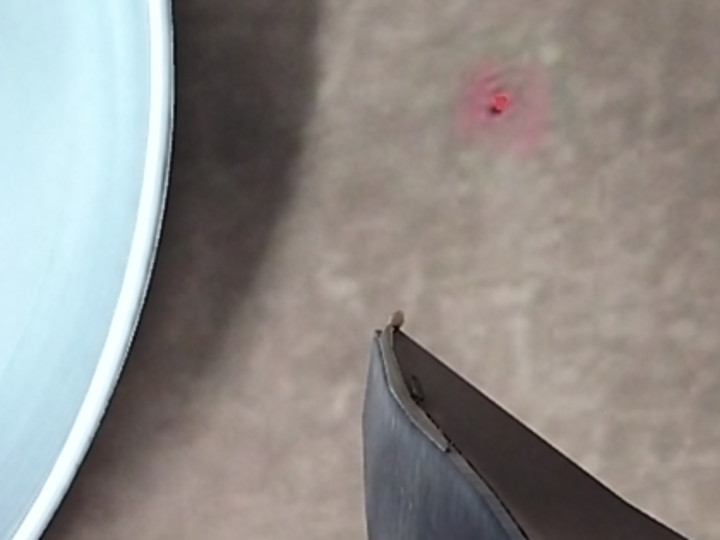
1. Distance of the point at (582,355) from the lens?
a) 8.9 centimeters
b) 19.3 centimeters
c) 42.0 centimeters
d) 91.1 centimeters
b) 19.3 centimeters
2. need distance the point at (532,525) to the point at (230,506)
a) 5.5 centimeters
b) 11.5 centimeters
b) 11.5 centimeters
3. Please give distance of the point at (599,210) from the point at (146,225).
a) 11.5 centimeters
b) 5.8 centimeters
b) 5.8 centimeters
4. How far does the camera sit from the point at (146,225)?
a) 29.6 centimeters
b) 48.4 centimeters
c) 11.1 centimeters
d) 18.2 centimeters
d) 18.2 centimeters
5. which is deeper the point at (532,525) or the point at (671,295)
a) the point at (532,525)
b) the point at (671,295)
b) the point at (671,295)
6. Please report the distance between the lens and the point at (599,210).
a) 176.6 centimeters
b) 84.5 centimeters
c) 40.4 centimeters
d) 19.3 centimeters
d) 19.3 centimeters
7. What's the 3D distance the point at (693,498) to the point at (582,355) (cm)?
2.2 centimeters.
